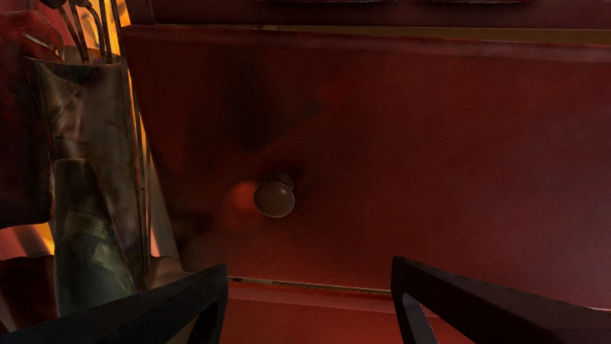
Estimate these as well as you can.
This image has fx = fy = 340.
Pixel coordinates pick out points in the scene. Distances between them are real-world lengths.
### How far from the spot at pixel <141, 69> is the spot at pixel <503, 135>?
229 mm.

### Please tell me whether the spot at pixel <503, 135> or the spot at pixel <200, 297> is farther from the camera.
The spot at pixel <503, 135>.

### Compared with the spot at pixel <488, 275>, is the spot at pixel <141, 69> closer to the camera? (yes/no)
Yes.

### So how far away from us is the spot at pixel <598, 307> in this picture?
279 mm.

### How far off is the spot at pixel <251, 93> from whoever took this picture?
210 mm.

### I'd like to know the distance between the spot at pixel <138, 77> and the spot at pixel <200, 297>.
167 mm.

